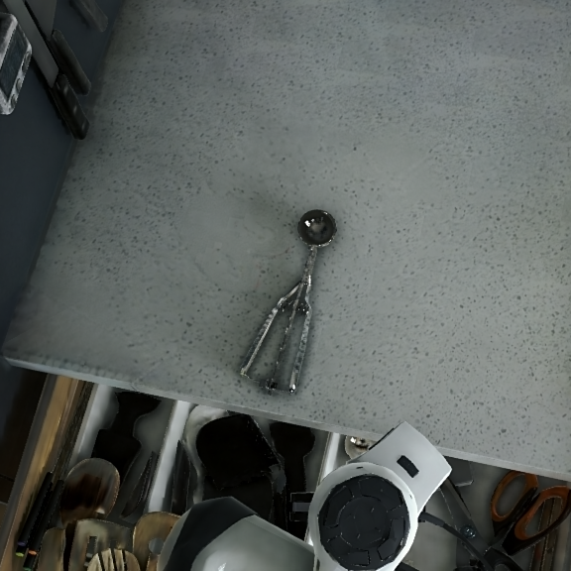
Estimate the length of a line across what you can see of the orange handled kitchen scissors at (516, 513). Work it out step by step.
Physical size ≈ 8.4 cm
Endpoints: (490, 503), (556, 528)
Size in pixels = √((556 − 490)² + (528 − 503)²) = 71 px
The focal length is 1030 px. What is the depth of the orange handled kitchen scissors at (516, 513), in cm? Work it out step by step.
Distance from the camera = focal length × physical size ÷ size in pixels = 1030 × 8.4 ÷ 71 = 121.9 cm
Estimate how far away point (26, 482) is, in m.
1.113
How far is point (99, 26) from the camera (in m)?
1.124
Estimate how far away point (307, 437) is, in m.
1.209
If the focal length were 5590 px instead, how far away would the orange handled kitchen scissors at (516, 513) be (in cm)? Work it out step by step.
Distance from the camera = focal length × physical size ÷ size in pixels = 5590 × 8.4 ÷ 71 = 661.4 cm
